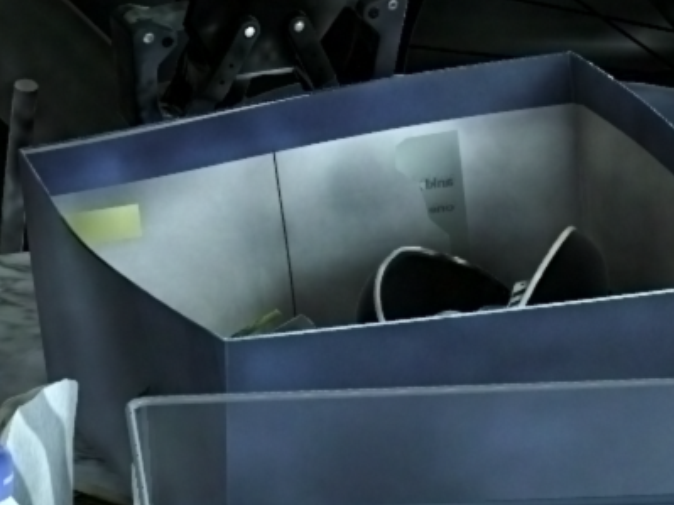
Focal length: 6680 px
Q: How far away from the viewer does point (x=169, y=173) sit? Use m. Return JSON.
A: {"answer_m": 3.06}
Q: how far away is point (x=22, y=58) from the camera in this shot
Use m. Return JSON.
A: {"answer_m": 4.95}
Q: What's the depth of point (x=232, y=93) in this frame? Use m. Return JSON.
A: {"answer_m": 5.01}
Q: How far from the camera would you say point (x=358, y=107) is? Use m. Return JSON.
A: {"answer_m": 3.08}
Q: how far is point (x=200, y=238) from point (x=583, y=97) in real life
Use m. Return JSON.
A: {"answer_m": 0.19}
